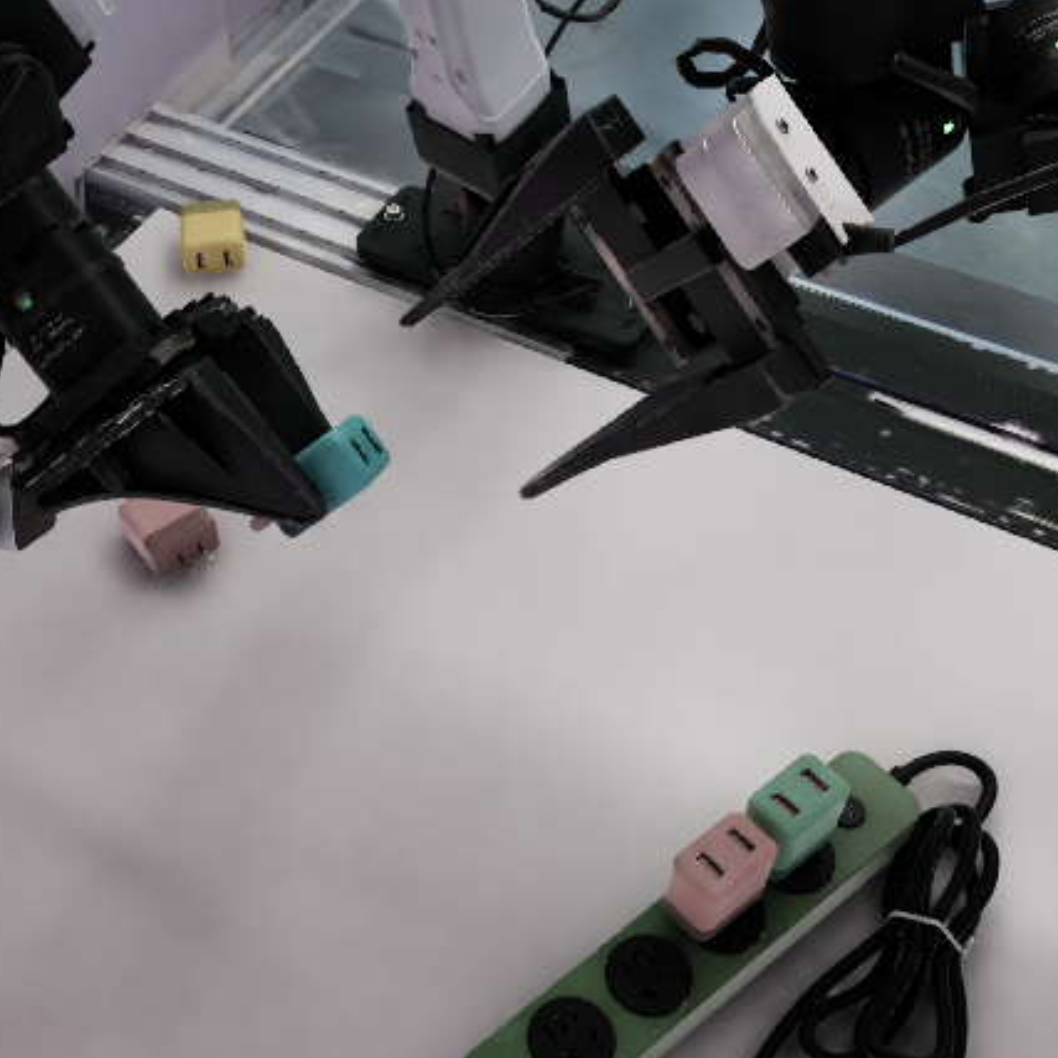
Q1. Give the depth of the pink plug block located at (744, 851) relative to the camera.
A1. 0.626 m

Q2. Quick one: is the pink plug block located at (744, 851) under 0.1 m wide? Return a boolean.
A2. true

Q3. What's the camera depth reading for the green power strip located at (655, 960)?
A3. 0.646 m

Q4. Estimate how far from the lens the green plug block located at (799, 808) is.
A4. 0.635 m

